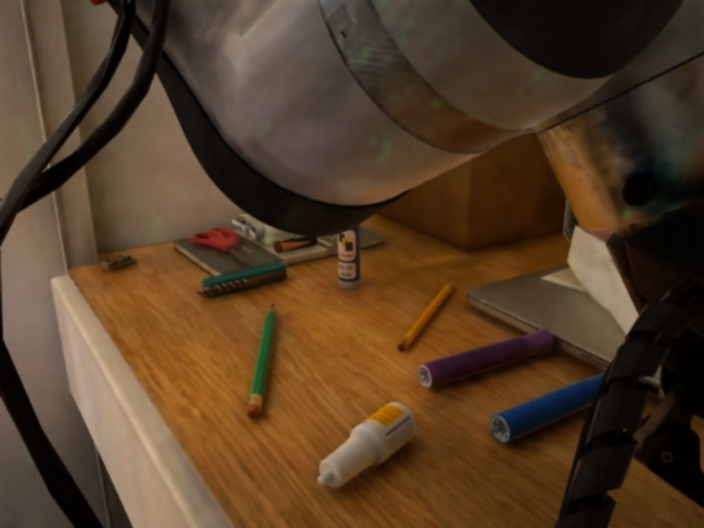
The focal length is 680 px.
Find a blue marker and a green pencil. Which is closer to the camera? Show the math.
Blue marker: pixel (541, 416), depth: about 42.4 cm
Green pencil: pixel (258, 374), depth: about 48.6 cm
Comparison: 42.4 < 48.6
Closer to the camera: blue marker
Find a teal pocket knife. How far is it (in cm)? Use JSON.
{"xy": [259, 272], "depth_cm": 66.7}
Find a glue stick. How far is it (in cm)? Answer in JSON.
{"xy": [345, 269], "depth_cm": 65.8}
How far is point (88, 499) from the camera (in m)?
0.818
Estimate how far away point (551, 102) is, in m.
0.191
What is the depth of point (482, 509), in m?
0.364
